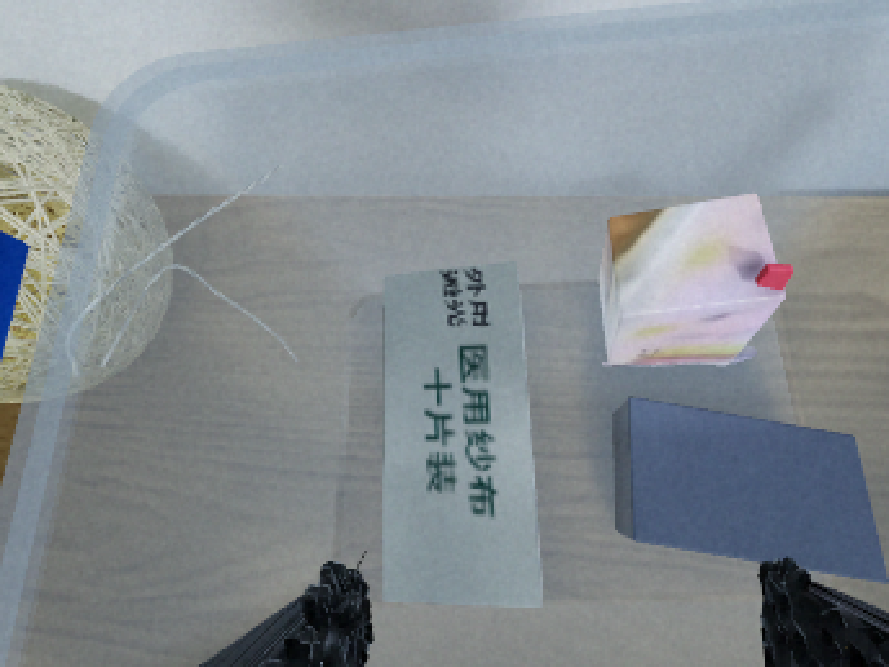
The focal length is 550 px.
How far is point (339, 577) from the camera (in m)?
0.067
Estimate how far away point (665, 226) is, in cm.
19.6
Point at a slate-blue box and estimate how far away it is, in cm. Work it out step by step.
Location: (820, 510)
Edge pixels: (740, 558), (764, 419)
Size in the image = √((764 - 740)² + (558 - 419)²) = 141 px
Real size ≈ 4.6 cm
Distance from the camera = focal length · real size / size in the image = 550 · 4.6 / 141 = 17.9 cm
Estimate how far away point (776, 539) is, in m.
0.176
